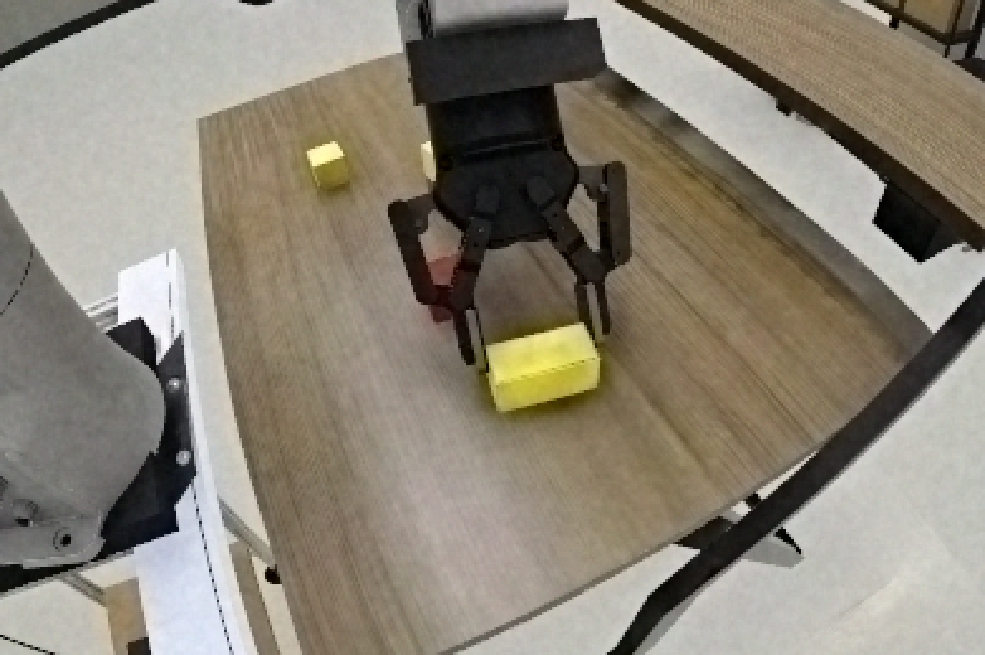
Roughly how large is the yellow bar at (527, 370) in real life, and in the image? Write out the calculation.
Real span ≈ 6.4 cm
Edges: (489, 380), (598, 352)
Span in the image = sqrt((598 - 489)^2 + (380 - 352)^2) = 113 px
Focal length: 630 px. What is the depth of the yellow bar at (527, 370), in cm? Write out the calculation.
Distance from the camera = focal length * real span / span in the image = 630 * 6.4 / 113 = 35.7 cm
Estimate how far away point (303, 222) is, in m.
0.501
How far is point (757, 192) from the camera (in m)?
0.509
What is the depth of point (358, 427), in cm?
36.5
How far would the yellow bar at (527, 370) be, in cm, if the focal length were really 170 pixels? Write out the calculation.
Distance from the camera = focal length * real span / span in the image = 170 * 6.4 / 113 = 9.6 cm
